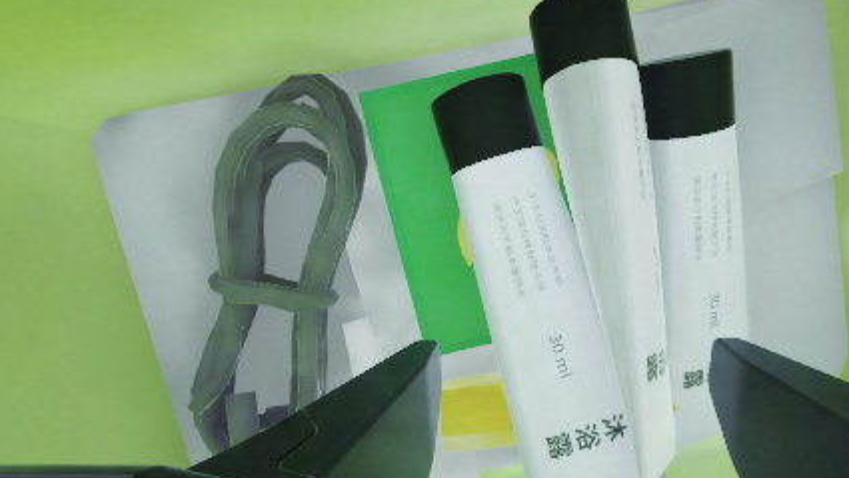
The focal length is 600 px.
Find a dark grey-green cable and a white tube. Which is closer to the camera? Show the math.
Dark grey-green cable: pixel (242, 187), depth ~ 15.7 cm
White tube: pixel (618, 151), depth ~ 13.4 cm
Compare the depths: 13.4 < 15.7
Closer: white tube
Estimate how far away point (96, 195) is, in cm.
17.0
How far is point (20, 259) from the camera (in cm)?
14.0
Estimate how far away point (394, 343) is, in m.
0.177
